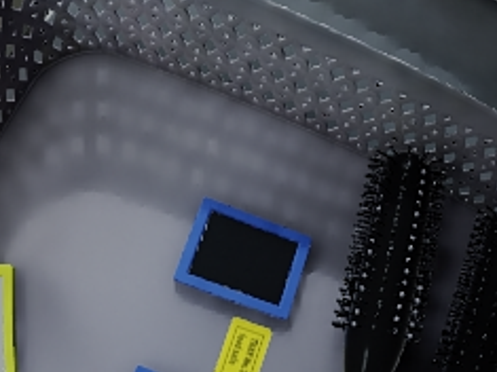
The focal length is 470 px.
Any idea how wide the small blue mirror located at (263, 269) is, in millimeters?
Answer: 54 millimeters
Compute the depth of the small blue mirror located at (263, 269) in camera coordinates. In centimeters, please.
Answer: 21.2 centimeters
